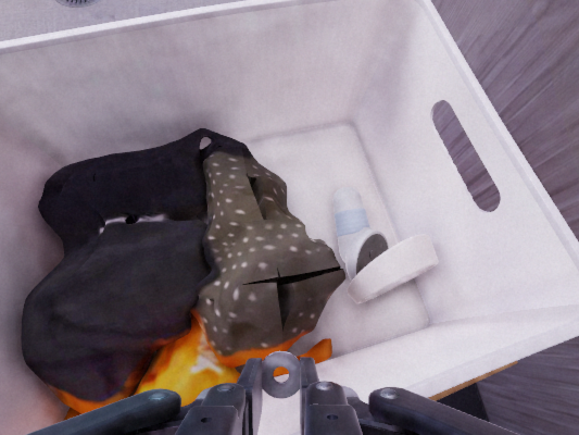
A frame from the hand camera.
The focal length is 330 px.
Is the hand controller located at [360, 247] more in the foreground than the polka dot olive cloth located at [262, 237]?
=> no
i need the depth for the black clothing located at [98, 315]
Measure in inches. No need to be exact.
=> approximately 9 inches
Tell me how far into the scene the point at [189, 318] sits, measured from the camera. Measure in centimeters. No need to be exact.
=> approximately 29 centimeters
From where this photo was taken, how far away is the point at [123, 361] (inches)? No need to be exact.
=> approximately 10 inches
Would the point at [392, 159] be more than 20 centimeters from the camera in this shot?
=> yes
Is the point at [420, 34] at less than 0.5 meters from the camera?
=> yes
